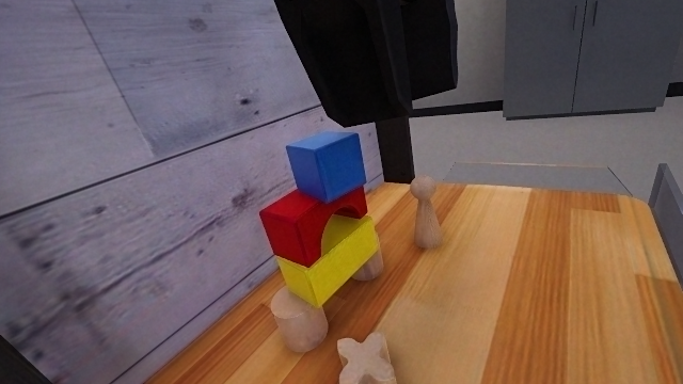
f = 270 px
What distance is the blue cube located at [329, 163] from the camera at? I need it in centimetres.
Close to 13.1 centimetres.

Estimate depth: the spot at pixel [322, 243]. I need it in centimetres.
15.9 centimetres, roughly.

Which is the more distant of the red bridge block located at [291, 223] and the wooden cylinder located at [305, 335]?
The wooden cylinder is more distant.

